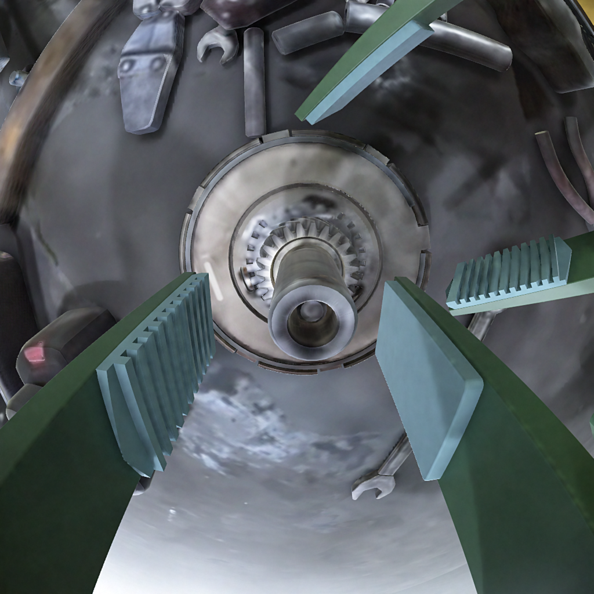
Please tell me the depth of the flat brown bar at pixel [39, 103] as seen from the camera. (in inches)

Somewhere near 4.6 in.

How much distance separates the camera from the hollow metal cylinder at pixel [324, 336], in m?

It's 0.086 m away.

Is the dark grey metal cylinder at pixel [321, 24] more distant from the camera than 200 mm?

No

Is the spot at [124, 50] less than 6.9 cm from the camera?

No

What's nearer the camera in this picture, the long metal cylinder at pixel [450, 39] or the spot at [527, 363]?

The long metal cylinder at pixel [450, 39] is nearer the lens.

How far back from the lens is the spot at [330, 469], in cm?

I'd estimate 24.6 cm.

